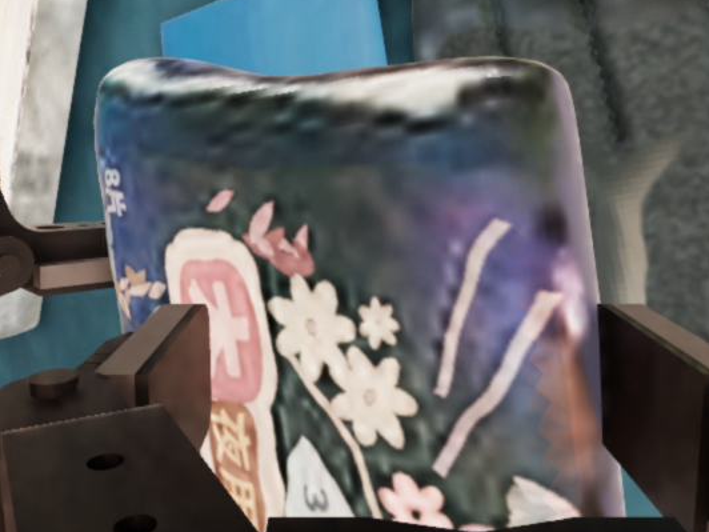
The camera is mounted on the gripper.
Input: Which is nearer in depth, the spot at (536, 415) or the spot at (164, 376)? Return JSON.
Output: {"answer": "spot at (164, 376)"}
Input: Please estimate how far the spot at (457, 347) lies from the spot at (168, 154). I need it in mm. Return JSON.
Output: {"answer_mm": 68}
Input: nearer the camera? the spot at (648, 188) or the spot at (392, 122)
Return JSON.
Output: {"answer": "spot at (392, 122)"}
Input: how much further back is the spot at (168, 154) compared to the spot at (457, 347)
I need it in mm. Return JSON.
Output: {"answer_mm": 27}
Input: Can you tell how far the spot at (315, 216) is from the camera (mm)? Return JSON.
Output: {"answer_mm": 122}
Input: Estimate the true distance between the spot at (164, 376) and the spot at (648, 188). I need it in mm. Return JSON.
Output: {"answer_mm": 175}
